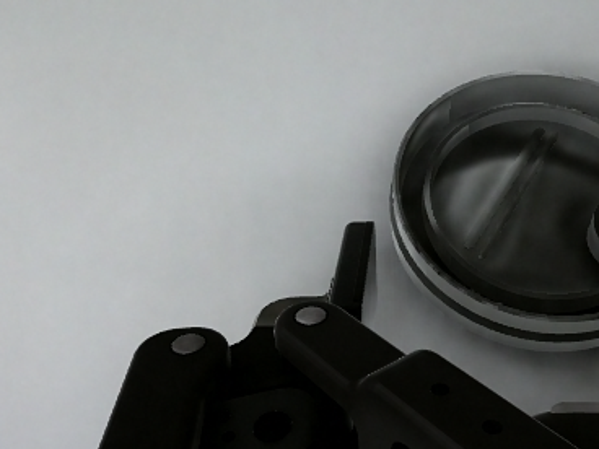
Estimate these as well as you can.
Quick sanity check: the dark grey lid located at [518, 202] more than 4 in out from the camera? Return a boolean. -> True
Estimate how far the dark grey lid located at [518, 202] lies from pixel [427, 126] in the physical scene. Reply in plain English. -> From pixel [427, 126] to the dark grey lid located at [518, 202] it is 1.4 in.
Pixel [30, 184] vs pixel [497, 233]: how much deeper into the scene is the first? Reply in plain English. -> Depth-wise, pixel [30, 184] exceeds pixel [497, 233] by 1.5 in.
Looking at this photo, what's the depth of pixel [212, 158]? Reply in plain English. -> The estimated depth of pixel [212, 158] from the camera is 8.8 in.
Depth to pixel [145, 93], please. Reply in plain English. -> In camera coordinates, pixel [145, 93] has a depth of 9.5 in.
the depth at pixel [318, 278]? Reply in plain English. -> Seen from the camera, pixel [318, 278] lies at a depth of 7.7 in.
